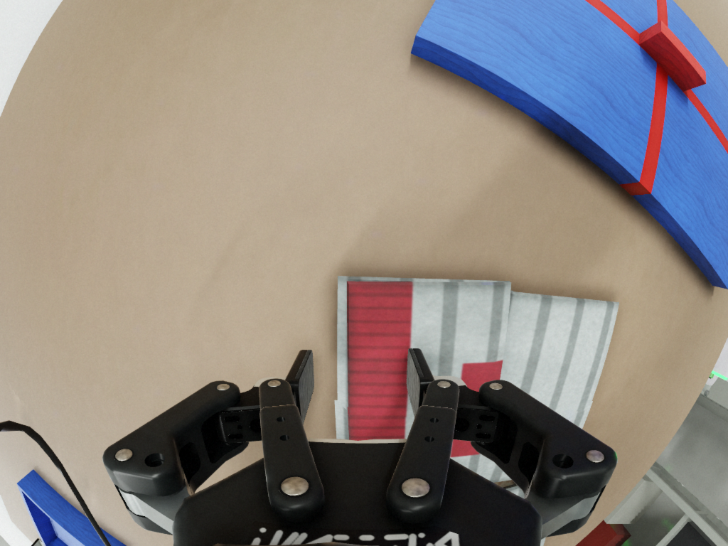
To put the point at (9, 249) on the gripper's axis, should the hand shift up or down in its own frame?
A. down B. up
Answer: B
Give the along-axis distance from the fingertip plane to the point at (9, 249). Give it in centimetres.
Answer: 1.5 centimetres
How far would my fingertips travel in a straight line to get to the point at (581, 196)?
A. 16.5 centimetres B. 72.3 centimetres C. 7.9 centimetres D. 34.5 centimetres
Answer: A
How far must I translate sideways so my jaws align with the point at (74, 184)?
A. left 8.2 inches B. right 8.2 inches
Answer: A
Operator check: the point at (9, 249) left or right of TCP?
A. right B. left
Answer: B
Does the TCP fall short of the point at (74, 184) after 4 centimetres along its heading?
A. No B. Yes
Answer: A
